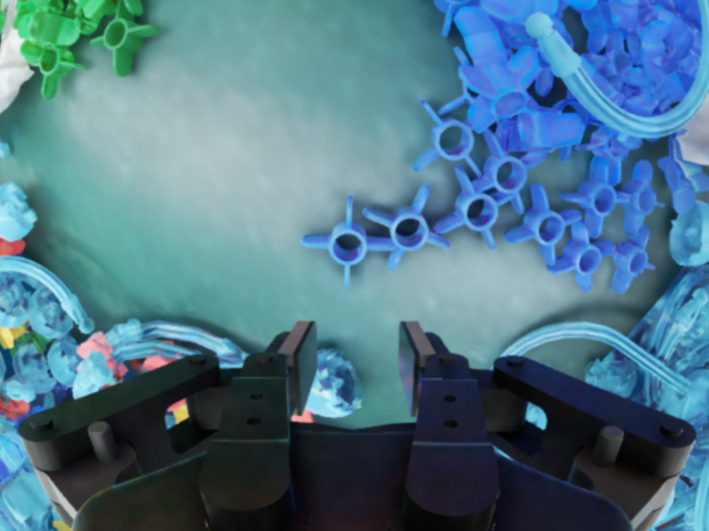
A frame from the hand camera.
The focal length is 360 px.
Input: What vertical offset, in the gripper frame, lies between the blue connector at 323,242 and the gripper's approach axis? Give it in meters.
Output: Up 0.035 metres
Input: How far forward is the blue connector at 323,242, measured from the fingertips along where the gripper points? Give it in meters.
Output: 0.077 metres
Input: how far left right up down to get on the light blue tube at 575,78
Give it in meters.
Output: Right 0.098 metres, up 0.114 metres
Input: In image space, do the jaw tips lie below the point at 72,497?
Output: No
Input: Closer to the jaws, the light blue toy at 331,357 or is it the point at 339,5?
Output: The light blue toy at 331,357
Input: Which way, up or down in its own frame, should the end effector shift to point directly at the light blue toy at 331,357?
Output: Down
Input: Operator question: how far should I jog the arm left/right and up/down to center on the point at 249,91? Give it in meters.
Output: Left 0.067 metres, up 0.125 metres
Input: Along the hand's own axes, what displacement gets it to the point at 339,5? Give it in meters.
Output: Left 0.012 metres, up 0.175 metres, forward 0.059 metres
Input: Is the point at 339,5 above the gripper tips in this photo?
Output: Yes
